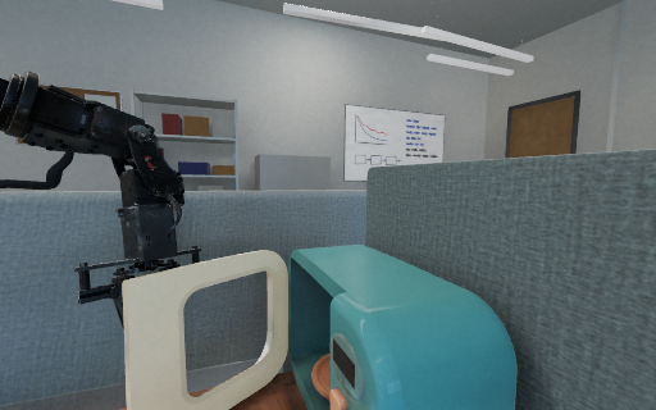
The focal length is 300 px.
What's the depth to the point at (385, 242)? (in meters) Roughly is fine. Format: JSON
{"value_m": 0.35}

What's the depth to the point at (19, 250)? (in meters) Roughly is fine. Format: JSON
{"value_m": 0.34}

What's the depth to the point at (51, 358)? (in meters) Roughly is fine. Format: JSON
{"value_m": 0.34}

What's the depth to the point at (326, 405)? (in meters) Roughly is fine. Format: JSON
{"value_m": 0.28}

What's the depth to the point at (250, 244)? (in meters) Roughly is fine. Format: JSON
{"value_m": 0.43}

